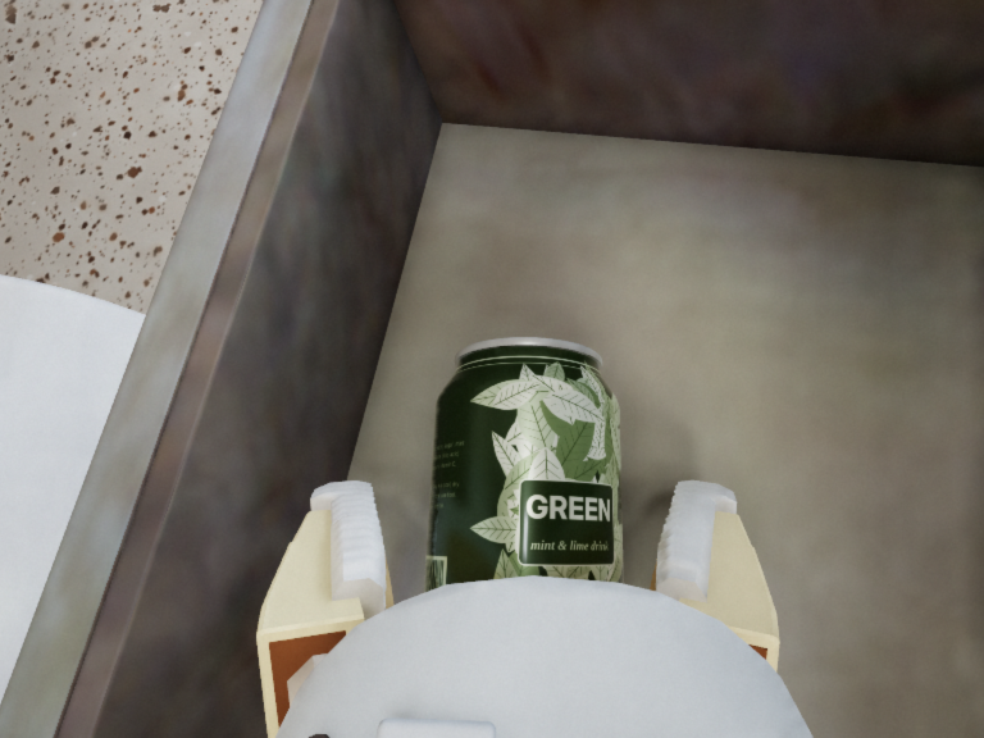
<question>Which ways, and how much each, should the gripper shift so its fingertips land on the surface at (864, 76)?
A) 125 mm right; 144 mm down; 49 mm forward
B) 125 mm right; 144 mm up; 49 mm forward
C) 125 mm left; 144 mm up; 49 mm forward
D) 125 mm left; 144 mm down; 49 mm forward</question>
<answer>B</answer>
